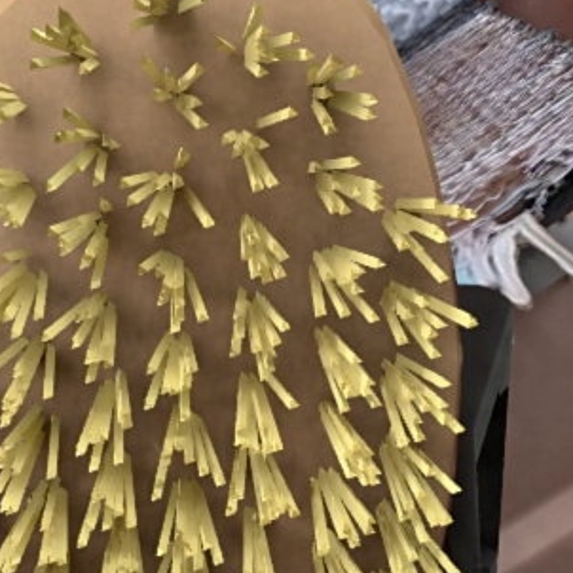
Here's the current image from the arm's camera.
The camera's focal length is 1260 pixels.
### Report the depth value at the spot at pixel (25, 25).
12.8cm, roughly.

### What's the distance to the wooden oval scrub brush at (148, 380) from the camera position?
Somewhere near 14.1cm.

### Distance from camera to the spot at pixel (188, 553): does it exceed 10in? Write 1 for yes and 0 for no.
0

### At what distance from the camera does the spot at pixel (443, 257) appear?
Roughly 13.9cm.

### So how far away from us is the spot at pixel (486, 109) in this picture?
59.5cm.

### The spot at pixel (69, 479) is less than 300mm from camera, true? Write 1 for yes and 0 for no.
1

